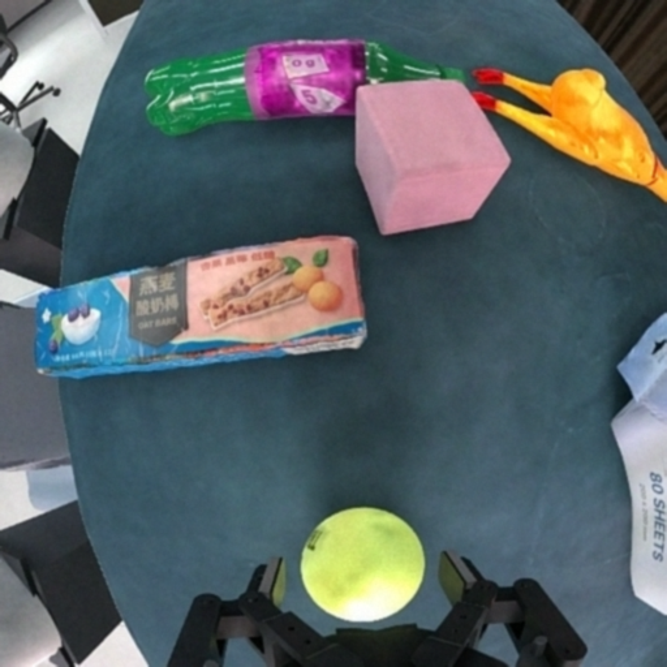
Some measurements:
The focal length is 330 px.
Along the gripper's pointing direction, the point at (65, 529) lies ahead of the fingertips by 15cm.
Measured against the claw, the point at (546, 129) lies right.
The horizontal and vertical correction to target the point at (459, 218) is 7cm to the right and 21cm up.
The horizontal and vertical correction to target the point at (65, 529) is 37cm to the left and 11cm down.
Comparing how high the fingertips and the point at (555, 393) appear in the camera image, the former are lower.
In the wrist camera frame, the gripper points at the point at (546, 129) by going up.
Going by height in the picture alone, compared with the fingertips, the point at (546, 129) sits higher.
